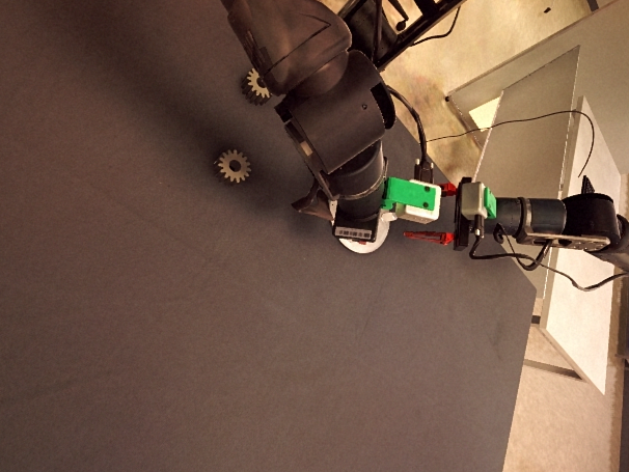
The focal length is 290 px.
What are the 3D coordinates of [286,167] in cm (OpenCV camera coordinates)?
(-4.2, -10.4, 44.1)

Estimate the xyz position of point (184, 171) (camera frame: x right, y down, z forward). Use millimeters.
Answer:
(-161, -80, 359)

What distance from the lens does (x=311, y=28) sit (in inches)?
6.48

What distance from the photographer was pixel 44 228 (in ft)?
0.928

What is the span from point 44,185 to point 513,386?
1.003m

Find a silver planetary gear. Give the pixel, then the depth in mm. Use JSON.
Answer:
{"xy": [223, 168], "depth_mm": 361}

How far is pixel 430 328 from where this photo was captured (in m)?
0.597

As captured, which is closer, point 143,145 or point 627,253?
point 143,145

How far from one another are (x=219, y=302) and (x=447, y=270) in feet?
1.618

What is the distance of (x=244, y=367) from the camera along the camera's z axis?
0.383 metres

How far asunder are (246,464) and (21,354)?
279 millimetres

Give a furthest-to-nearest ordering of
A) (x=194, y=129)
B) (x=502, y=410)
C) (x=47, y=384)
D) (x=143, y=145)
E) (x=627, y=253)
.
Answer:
1. (x=502, y=410)
2. (x=627, y=253)
3. (x=194, y=129)
4. (x=143, y=145)
5. (x=47, y=384)

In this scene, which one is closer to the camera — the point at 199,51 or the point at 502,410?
the point at 199,51

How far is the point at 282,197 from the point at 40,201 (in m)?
0.268

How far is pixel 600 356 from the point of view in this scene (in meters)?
1.544

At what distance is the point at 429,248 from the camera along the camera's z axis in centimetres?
61.5

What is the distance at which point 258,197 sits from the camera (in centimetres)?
41.2

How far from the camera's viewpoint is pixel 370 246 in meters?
0.512
